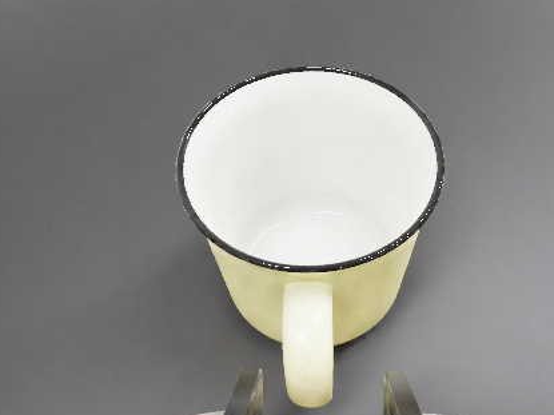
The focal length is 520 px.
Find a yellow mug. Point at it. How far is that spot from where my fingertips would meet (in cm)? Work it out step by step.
Where the fingertips would meet: at (323, 394), depth ≈ 17.6 cm
Yellow mug: at (291, 146), depth ≈ 23.8 cm
Ahead = object depth - fingertip depth = 23.8 - 17.6 = 6.2 cm
Right of the fingertips ≈ -1.4 cm
Down from the fingertips ≈ -10.0 cm
Distance = √(ahead² + right² + down²) = √(6.2² + (-1.4)² + (-10.0)²) = 11.8 cm
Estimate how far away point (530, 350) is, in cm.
24.2
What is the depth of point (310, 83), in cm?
21.2
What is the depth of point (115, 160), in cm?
29.9
